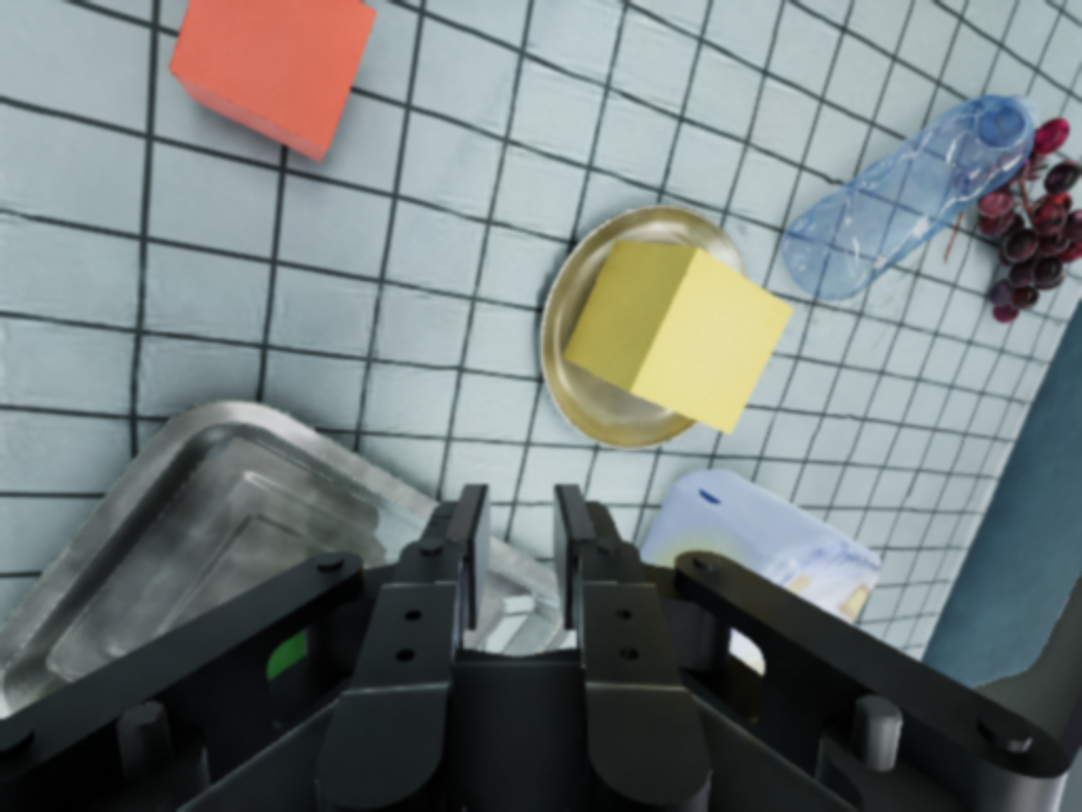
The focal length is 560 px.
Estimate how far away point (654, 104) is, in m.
0.289
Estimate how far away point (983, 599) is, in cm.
60.9
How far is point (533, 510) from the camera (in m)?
0.335
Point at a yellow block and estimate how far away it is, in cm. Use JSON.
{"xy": [677, 320], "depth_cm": 24.6}
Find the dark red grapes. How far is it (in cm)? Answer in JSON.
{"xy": [1036, 252], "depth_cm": 40.9}
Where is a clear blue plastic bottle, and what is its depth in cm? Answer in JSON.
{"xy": [884, 233], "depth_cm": 30.5}
